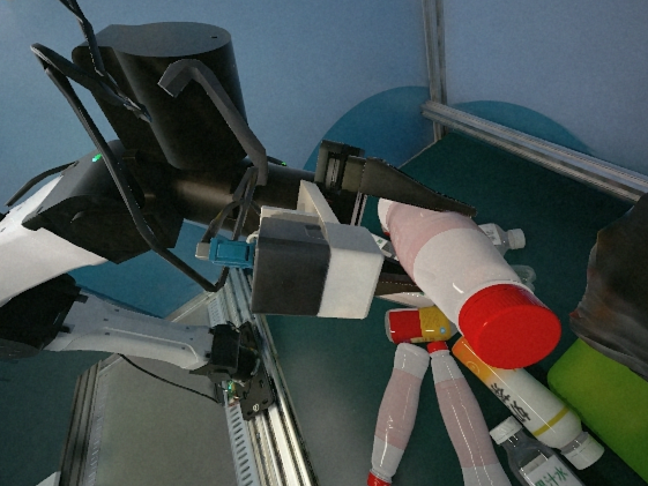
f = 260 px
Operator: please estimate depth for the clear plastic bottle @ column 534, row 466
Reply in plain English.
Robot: Maybe 291 millimetres.
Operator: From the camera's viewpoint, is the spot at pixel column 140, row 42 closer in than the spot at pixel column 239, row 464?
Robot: yep
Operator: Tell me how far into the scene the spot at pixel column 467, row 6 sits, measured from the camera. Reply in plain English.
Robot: Around 530 millimetres.
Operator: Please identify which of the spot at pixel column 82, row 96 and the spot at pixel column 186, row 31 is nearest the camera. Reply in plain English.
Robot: The spot at pixel column 186, row 31 is nearer the lens.
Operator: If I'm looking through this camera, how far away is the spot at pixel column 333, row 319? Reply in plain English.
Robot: It's 567 millimetres away.
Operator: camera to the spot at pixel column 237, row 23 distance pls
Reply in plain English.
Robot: It's about 479 millimetres away.
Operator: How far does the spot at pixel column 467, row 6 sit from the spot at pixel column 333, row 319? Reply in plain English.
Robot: ~686 millimetres
